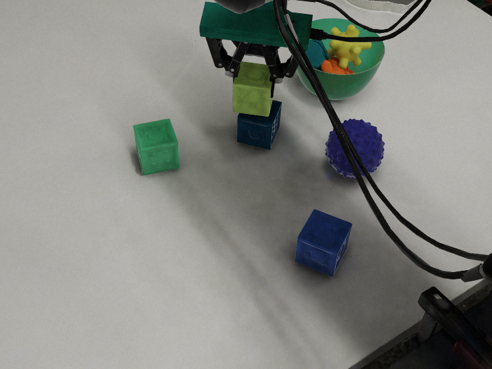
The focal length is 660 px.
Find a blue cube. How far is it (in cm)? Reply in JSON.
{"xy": [324, 234], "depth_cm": 83.5}
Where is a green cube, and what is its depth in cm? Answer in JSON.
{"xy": [159, 133], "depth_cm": 94.7}
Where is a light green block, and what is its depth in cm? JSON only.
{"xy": [255, 74], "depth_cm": 94.4}
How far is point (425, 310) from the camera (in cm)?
67.0
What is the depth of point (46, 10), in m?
1.24
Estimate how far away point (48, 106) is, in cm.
105.8
